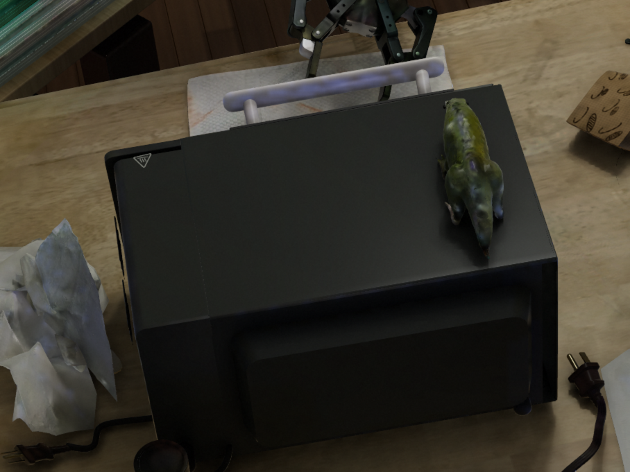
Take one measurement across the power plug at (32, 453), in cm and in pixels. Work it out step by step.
Physical size ≈ 5.9 cm
Edges: (2, 456), (69, 451)
Size in pixels = √((69 − 2)² + (456 − 451)²) = 67 px
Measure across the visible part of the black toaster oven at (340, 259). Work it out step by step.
Physical size ≈ 34.9 cm
Edges: (129, 296), (546, 224)
Size in pixels = √((546 − 129)² + (296 − 224)²) = 423 px
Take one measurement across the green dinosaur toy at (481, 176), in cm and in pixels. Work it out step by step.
Physical size ≈ 4.8 cm
Edges: (444, 183), (502, 173)
Size in pixels = √((502 − 444)² + (183 − 173)²) = 59 px
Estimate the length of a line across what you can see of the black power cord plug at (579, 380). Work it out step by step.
Physical size ≈ 2.8 cm
Edges: (569, 381), (600, 379)
Size in pixels = √((600 − 569)² + (381 − 379)²) = 31 px
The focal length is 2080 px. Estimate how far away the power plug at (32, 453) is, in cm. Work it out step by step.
Depth = focal length × physical size / size in pixels = 2080 × 5.9 / 67 = 183.2 cm
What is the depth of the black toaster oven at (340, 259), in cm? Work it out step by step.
Depth = focal length × physical size / size in pixels = 2080 × 34.9 / 423 = 171.6 cm
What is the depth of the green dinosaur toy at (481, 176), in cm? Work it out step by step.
Depth = focal length × physical size / size in pixels = 2080 × 4.8 / 59 = 169.2 cm
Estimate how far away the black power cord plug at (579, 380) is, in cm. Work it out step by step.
Depth = focal length × physical size / size in pixels = 2080 × 2.8 / 31 = 187.9 cm
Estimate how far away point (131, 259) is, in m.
1.74
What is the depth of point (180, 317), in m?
1.69
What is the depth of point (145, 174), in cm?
180.6
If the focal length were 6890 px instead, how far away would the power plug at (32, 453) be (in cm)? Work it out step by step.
Depth = focal length × physical size / size in pixels = 6890 × 5.9 / 67 = 606.7 cm
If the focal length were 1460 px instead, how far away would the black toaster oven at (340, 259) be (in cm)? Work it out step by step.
Depth = focal length × physical size / size in pixels = 1460 × 34.9 / 423 = 120.5 cm
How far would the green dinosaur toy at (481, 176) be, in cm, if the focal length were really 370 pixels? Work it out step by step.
Depth = focal length × physical size / size in pixels = 370 × 4.8 / 59 = 30.1 cm
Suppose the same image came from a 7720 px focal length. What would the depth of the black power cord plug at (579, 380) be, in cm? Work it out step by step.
Depth = focal length × physical size / size in pixels = 7720 × 2.8 / 31 = 697.3 cm
